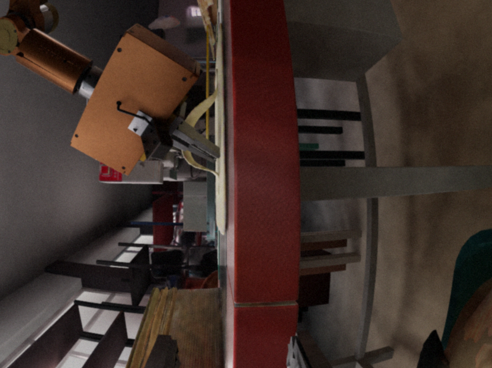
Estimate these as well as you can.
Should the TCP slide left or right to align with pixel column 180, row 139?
Left.

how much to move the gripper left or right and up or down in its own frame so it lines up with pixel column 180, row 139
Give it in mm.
Left by 46 mm, up by 84 mm.

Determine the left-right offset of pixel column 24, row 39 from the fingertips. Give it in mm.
Left by 204 mm.

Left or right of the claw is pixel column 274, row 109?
Right.

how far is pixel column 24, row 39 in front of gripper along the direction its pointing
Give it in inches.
5.9 in.

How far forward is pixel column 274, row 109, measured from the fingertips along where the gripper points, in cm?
12.2 cm.

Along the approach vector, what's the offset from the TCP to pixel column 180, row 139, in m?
0.239 m.

